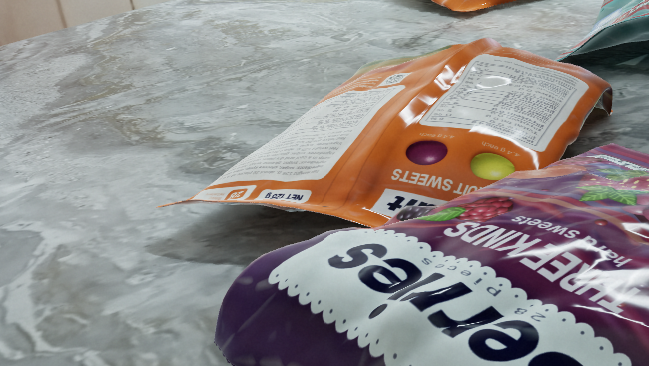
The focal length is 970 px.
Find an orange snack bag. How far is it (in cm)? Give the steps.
Location: (525, 99)
Endpoints: (208, 203), (585, 69)
Size in pixels = √((585 - 208)² + (203 - 69)²) = 400 px
Real size ≈ 14.7 cm
Distance = focal length × real size / size in pixels = 970 × 14.7 / 400 = 35.6 cm
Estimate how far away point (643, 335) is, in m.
0.184
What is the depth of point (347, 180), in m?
0.320
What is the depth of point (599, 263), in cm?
20.6
